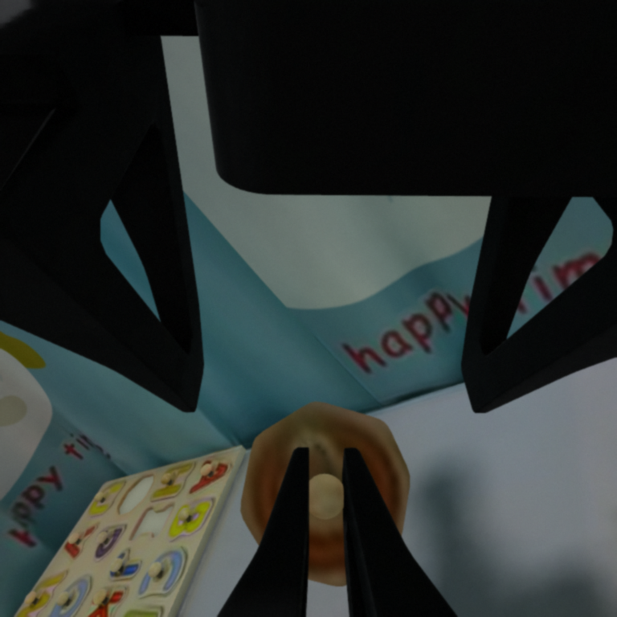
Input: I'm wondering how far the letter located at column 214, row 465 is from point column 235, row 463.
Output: approx. 24 mm
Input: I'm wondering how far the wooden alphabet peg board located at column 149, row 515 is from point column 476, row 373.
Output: approx. 391 mm
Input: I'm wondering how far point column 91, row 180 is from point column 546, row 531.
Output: approx. 227 mm
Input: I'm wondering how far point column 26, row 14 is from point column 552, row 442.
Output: approx. 261 mm
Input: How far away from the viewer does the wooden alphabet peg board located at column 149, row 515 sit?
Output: approx. 425 mm
